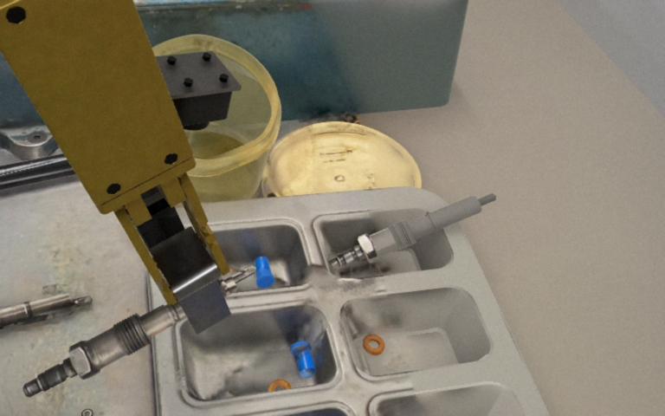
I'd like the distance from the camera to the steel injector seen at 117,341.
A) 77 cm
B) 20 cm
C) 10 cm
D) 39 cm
D
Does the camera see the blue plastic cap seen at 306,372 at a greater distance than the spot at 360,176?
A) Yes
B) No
B
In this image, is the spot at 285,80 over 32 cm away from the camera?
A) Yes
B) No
A
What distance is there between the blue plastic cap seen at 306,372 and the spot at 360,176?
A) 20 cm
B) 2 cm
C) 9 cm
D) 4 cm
A
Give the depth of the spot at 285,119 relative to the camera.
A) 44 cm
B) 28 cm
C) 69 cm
C
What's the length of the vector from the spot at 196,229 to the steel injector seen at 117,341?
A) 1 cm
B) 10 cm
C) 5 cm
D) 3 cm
B
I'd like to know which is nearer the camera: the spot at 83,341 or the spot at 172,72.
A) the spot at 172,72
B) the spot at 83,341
A
